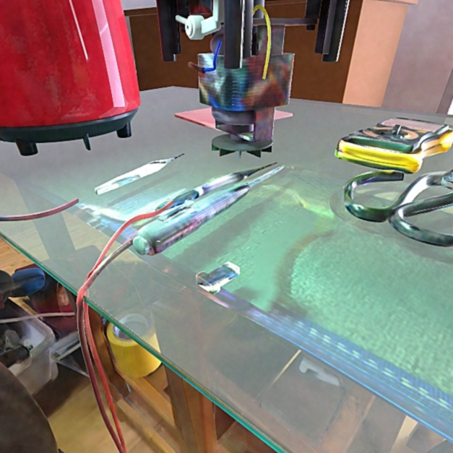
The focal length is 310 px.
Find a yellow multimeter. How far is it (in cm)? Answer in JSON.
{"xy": [397, 138], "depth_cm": 29.0}
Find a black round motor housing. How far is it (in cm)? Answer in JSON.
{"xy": [254, 42], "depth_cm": 26.5}
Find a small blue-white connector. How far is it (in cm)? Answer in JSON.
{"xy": [229, 269], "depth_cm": 16.1}
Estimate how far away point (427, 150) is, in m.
0.303
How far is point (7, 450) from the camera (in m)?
0.304
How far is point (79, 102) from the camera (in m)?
0.317
